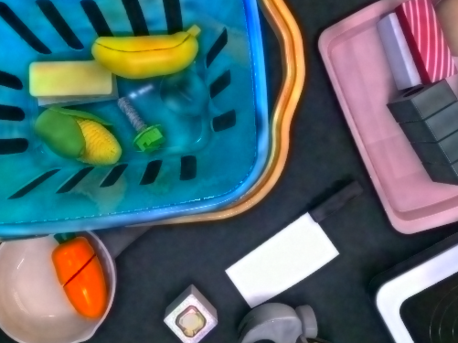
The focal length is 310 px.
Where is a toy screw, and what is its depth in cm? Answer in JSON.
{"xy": [143, 140], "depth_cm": 28.4}
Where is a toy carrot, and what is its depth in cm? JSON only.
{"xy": [63, 261], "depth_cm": 27.3}
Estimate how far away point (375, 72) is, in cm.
31.2
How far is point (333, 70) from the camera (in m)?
0.304
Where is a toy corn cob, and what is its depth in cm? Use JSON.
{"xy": [68, 144], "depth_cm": 26.4}
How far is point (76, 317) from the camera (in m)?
0.304
